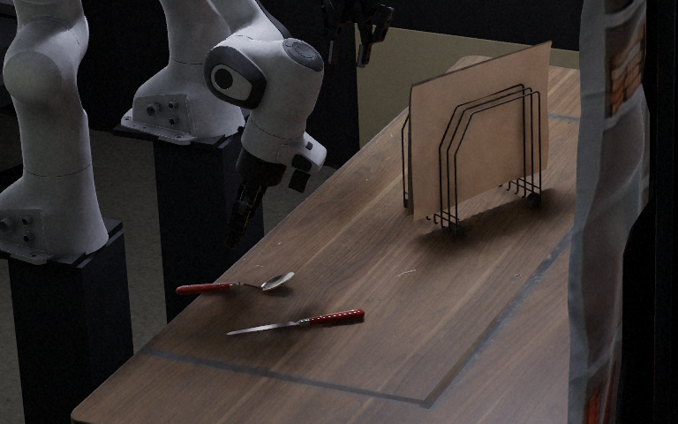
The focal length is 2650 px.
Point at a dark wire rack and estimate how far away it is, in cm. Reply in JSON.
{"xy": [534, 197], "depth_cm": 439.6}
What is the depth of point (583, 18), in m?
3.295
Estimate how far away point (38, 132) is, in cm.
420.8
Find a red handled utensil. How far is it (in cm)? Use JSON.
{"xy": [221, 285], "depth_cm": 416.4}
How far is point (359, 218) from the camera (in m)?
4.391
